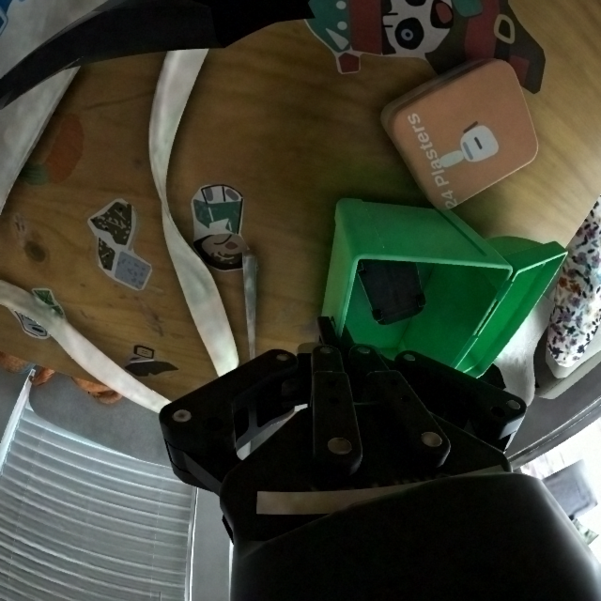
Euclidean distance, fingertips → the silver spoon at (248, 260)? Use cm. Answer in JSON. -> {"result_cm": 6.2}
